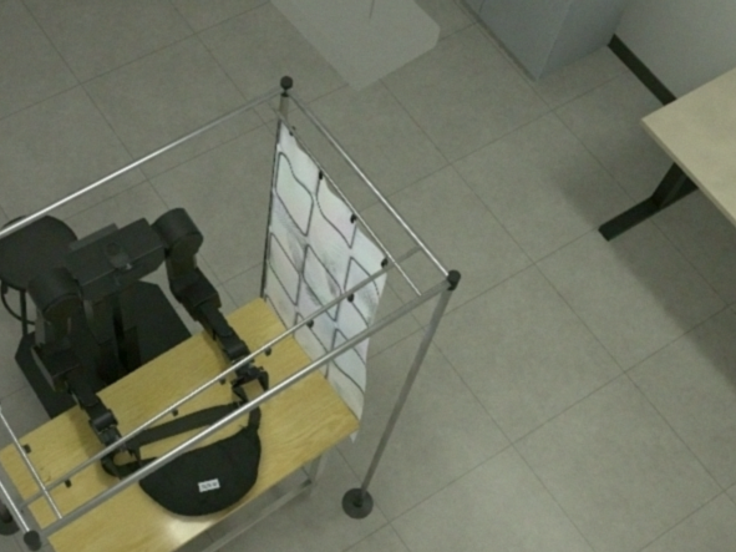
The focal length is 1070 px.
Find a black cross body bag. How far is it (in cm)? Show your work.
Location: (226, 477)
Endpoints: (159, 503), (261, 452)
Span in the image = √((261 - 159)² + (503 - 452)²) = 114 px
Physical span ≈ 34.8 cm
Depth = focal length · physical span / span in the image = 1070 · 34.8 / 114 = 326.6 cm
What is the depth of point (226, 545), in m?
3.928
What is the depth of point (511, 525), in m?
4.050
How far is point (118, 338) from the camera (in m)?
3.745
